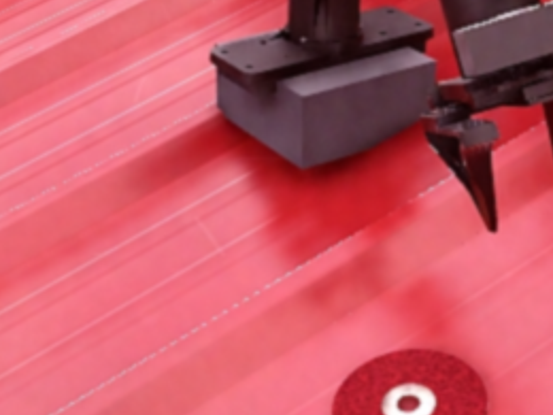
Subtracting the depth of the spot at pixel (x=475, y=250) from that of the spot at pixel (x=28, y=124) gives 11.6 inches.
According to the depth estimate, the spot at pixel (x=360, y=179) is 43.1 inches from the camera.
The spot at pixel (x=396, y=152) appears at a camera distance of 43.9 inches.
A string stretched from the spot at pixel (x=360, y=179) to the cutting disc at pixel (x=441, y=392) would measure 10.2 inches.
